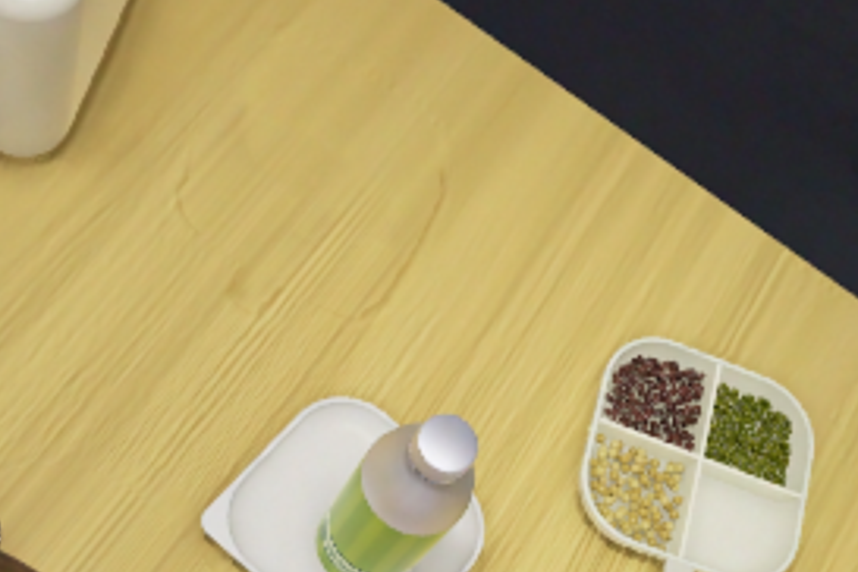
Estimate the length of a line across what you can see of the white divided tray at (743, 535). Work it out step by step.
True size: about 15.4 cm
Opposite edges: (584, 452), (804, 507)
Apparent size = sqrt((804 - 584)^2 + (507 - 452)^2) = 227 px
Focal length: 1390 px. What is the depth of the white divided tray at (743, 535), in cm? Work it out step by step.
Distance from the camera = focal length * true size / apparent size = 1390 * 15.4 / 227 = 94.3 cm
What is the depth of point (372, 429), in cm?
88.3
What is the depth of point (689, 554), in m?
0.915
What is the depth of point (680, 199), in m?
1.020
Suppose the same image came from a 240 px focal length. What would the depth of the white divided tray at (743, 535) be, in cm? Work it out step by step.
Distance from the camera = focal length * true size / apparent size = 240 * 15.4 / 227 = 16.3 cm
